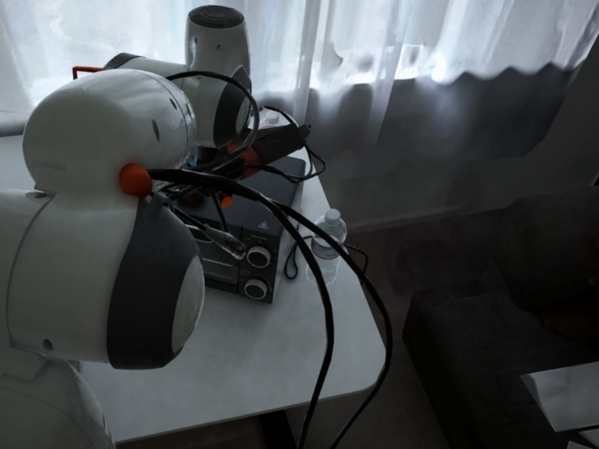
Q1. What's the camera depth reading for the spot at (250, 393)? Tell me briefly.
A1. About 114.3cm.

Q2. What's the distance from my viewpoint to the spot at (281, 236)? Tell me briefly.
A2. Roughly 112.8cm.

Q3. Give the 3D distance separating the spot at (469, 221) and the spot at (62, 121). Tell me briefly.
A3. 218.2cm

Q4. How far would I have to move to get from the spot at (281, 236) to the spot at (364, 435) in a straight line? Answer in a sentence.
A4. That's roughly 99.0cm.

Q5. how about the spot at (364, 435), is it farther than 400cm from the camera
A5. No.

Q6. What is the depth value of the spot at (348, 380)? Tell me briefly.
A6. 117.6cm.

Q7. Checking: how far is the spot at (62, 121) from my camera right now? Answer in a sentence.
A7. The spot at (62, 121) sits about 43.3cm away.

